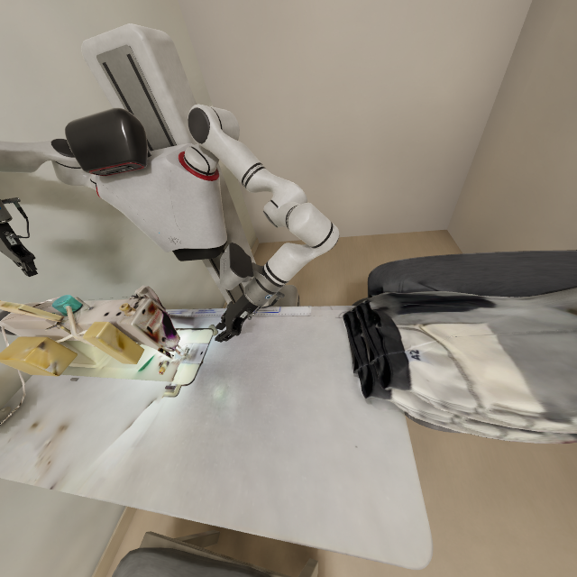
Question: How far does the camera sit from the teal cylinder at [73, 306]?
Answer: The teal cylinder at [73, 306] sits about 20.2 inches away.

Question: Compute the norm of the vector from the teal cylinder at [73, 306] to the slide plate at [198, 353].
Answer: Approximately 12.4 inches.

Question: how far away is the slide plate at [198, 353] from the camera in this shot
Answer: 24.8 inches, roughly.

